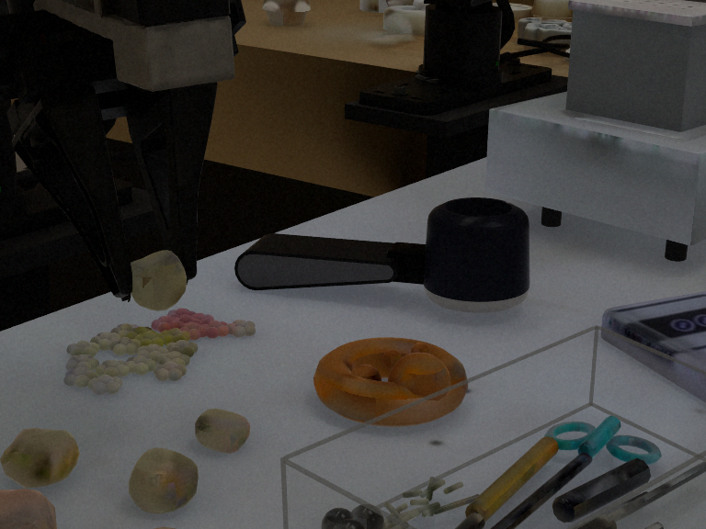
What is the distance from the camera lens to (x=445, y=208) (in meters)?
0.646

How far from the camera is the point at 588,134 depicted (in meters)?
0.736

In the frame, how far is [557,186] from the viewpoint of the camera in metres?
0.759

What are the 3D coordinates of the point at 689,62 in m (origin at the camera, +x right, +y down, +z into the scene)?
(0.183, -0.110, 0.725)

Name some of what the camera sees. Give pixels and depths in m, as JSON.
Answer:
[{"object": "short black rod", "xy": [586, 504], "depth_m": 0.455}, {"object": "clear tool organizer", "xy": [635, 381], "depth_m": 0.533}, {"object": "white electric box", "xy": [685, 121], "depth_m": 0.737}]

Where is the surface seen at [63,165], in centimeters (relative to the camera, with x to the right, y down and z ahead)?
(-11.1, -3.8, 51.7)

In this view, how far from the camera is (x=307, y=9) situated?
60.18 inches

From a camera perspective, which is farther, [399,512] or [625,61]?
[625,61]

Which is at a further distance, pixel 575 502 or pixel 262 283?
pixel 262 283

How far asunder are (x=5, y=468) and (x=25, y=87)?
13.5 centimetres

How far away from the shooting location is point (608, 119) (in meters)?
0.762

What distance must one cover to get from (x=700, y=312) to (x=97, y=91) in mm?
302

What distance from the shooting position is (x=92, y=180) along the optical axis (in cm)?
47.9

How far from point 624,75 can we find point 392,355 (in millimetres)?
293

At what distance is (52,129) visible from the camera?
1.581 ft

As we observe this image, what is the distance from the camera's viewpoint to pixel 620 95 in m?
0.758

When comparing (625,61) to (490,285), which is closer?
(490,285)

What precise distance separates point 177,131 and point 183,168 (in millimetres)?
14
